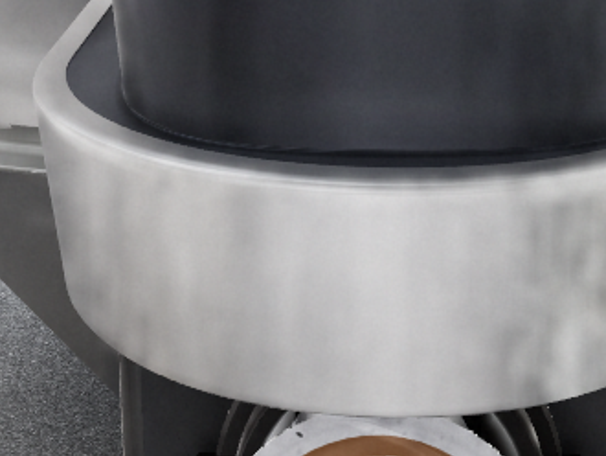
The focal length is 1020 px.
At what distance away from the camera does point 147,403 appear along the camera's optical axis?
187 mm

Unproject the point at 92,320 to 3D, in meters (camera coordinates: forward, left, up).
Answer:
(0.139, 0.028, -0.012)

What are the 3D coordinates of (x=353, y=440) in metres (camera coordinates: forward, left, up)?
(0.149, -0.007, -0.031)

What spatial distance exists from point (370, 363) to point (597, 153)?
0.036m

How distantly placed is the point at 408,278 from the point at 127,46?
43 mm

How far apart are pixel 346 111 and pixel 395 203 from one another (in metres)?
0.013

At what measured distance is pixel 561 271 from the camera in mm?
114

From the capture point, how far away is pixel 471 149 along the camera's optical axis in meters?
0.114

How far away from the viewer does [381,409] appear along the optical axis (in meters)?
0.122

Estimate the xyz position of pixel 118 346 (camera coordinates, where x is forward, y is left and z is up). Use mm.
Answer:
(136, 24, -15)

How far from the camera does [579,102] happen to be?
0.370 feet

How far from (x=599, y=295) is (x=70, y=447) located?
0.391 metres

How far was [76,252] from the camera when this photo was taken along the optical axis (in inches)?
5.32

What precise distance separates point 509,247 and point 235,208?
0.030 m

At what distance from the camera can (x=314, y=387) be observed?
0.122 m

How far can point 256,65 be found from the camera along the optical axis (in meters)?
0.112

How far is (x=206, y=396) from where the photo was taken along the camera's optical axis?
186 mm

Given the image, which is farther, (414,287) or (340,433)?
(340,433)
